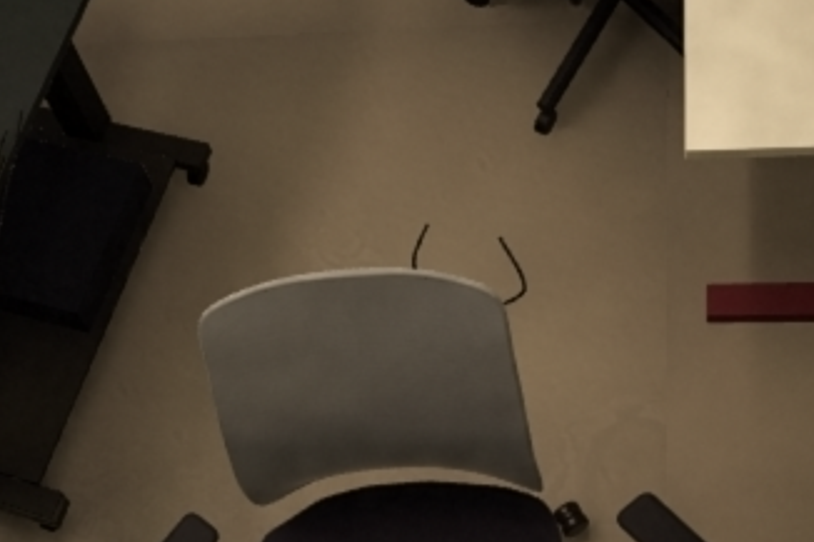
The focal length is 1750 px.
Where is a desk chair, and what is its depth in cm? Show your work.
Position in the image: (280, 370)
Edge pixels: (212, 392), (519, 375)
Apparent size = sqrt((519 - 212)**2 + (392 - 375)**2) = 307 px
True size ~ 44.0 cm
Distance = focal length * true size / apparent size = 1750 * 44.0 / 307 = 250.8 cm
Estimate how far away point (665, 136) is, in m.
3.621
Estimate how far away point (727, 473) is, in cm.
331.8
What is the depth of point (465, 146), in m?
3.709
